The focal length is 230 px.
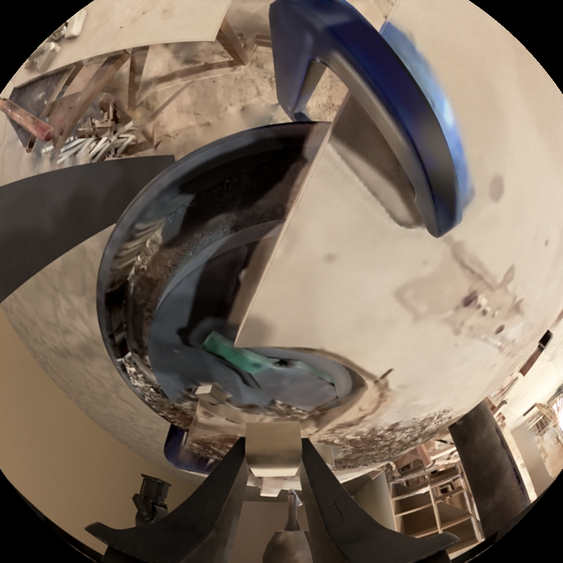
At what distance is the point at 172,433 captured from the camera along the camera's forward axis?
0.214 metres

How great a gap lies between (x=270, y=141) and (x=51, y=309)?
1839 mm

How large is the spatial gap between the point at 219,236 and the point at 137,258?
5.5 centimetres

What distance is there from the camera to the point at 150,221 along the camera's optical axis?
0.097m

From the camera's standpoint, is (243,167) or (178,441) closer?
(243,167)

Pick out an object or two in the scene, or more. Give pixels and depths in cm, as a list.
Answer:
- shavings (399, 432): 16.8 cm
- grey scrap (291, 375): 12.9 cm
- pale wood block (272, 453): 7.6 cm
- blue clamp (393, 98): 4.0 cm

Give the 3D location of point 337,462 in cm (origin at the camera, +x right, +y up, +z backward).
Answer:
(6.6, -21.2, -21.1)

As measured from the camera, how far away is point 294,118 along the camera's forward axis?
0.522 feet

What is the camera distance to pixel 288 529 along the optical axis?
118 millimetres

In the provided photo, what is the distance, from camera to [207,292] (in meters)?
0.108

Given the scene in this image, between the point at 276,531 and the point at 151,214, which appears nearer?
the point at 151,214

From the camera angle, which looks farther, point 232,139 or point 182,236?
point 182,236

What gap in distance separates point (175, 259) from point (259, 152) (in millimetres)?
71

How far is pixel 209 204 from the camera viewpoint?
0.329ft

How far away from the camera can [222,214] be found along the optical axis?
103 mm

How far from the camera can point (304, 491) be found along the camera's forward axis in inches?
2.67

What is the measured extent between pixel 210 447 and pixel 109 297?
170 millimetres

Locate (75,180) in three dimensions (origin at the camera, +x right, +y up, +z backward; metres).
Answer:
(-0.365, 0.178, -0.269)
